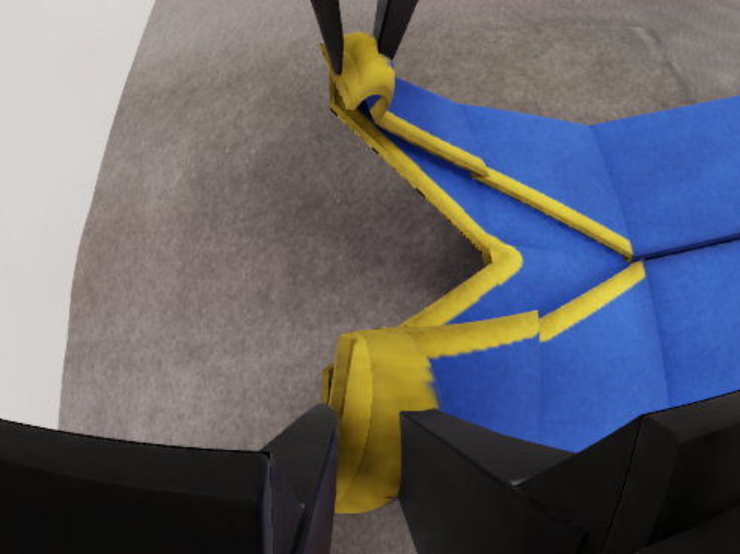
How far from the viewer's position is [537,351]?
0.463ft

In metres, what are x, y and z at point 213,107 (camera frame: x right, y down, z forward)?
(-0.141, -0.155, 0.375)

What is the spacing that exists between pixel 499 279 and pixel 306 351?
0.419ft

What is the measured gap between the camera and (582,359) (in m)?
0.153

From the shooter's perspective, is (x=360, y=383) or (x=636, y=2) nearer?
(x=360, y=383)

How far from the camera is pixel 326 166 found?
297mm

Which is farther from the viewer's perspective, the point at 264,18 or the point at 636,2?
the point at 264,18

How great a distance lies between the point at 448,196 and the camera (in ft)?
0.607

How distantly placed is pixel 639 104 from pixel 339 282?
210 millimetres

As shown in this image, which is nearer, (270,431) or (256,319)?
(270,431)

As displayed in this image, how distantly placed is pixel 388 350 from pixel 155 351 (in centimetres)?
26.5

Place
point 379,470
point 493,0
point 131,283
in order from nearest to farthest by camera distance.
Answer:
point 379,470
point 493,0
point 131,283

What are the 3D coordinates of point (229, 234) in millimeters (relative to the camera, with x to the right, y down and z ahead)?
(-100, -30, 311)

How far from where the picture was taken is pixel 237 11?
0.428 metres

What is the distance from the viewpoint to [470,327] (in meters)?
0.124

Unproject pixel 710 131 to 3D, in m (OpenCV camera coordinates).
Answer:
(0.191, -0.073, 0.192)

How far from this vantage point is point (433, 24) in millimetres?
305

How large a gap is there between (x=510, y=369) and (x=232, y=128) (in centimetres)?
31.0

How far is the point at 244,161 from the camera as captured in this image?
13.02 inches

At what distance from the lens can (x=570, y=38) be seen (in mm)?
255

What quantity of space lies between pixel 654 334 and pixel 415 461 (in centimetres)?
15.4

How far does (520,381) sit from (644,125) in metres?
0.173

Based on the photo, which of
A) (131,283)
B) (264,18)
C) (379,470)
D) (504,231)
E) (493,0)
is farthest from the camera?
(264,18)
